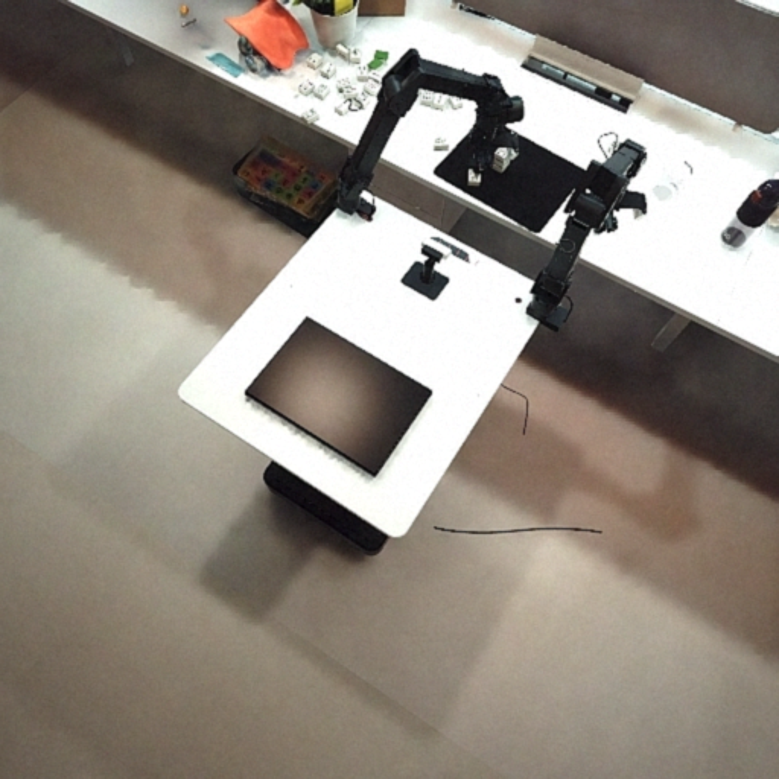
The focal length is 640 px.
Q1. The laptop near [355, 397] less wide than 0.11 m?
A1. No.

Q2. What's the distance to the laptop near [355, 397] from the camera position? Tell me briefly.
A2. About 1.6 m.

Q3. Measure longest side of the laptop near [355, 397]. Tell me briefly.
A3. close to 0.4 m

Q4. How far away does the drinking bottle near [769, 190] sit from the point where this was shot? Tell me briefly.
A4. 1.6 m.

